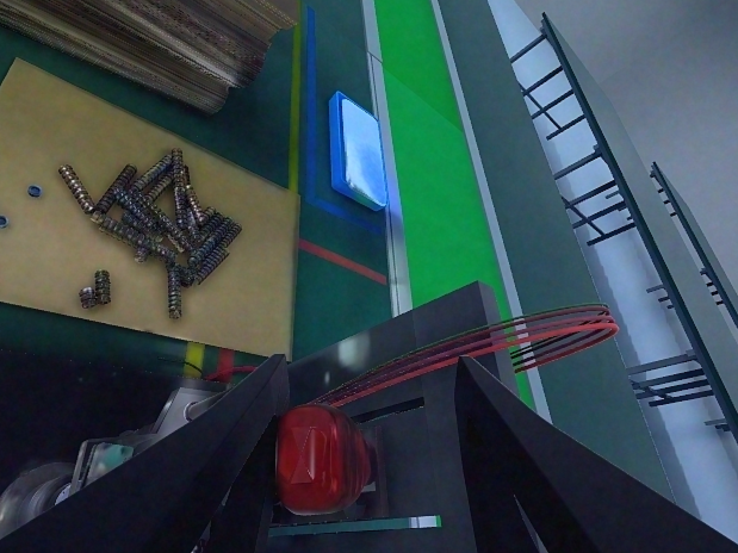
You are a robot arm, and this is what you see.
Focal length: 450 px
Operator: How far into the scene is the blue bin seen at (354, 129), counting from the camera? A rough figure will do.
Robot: About 76 centimeters
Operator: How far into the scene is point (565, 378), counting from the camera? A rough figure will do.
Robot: About 106 centimeters
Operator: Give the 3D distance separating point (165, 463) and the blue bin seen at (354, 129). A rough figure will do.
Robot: About 75 centimeters
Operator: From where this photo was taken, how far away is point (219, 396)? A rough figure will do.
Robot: About 26 centimeters
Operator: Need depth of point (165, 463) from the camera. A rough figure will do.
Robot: About 6 centimeters
